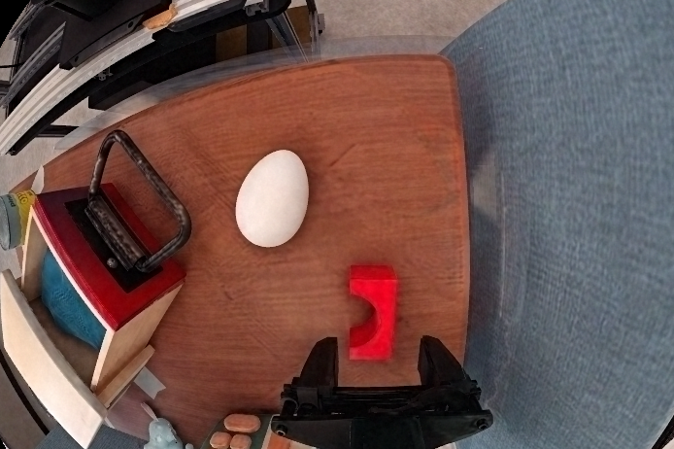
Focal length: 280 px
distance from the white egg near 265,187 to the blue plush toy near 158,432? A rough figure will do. 32cm
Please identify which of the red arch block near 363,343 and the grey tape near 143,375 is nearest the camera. The red arch block
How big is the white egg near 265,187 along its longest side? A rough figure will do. 6cm
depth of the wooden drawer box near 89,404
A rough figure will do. 11cm
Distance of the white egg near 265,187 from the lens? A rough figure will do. 14cm
